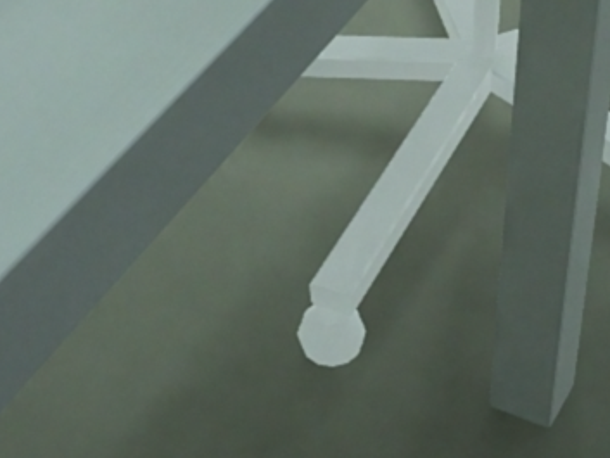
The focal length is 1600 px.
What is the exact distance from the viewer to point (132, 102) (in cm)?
27.5

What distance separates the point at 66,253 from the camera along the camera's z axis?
0.850 feet

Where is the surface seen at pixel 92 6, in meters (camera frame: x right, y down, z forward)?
(-0.039, -0.041, 0.296)

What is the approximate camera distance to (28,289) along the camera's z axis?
25.2 centimetres

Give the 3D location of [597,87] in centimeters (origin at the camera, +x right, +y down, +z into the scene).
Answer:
(18.0, -8.7, 97.4)

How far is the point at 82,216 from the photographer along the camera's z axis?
26.0 centimetres

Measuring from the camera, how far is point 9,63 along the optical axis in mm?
284

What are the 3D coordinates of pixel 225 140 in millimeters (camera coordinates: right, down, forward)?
(-15, -16, 298)

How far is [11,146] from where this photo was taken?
0.267 m

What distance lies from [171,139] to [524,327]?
86.5 cm

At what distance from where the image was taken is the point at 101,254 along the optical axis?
0.270 meters

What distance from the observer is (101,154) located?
26.5 centimetres

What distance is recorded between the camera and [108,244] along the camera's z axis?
0.271m

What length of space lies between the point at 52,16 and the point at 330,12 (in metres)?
0.059
